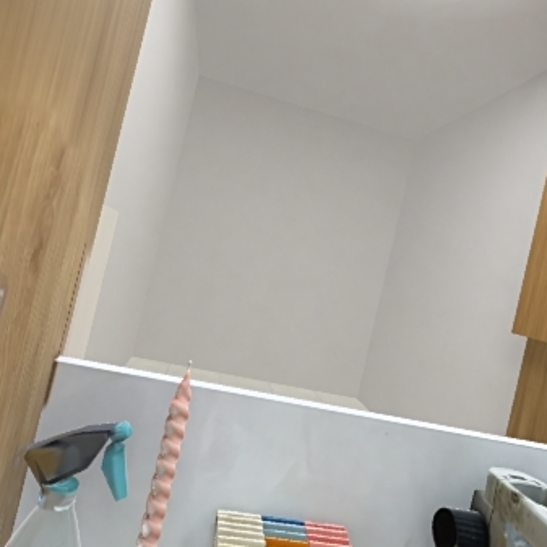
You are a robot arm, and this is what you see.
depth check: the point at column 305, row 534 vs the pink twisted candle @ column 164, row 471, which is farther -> point at column 305, row 534
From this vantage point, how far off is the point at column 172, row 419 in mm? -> 403
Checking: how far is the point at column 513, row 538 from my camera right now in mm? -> 451
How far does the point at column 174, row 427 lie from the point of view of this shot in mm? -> 400
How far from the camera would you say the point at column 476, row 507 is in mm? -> 489
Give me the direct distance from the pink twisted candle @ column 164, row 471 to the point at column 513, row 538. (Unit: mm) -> 388
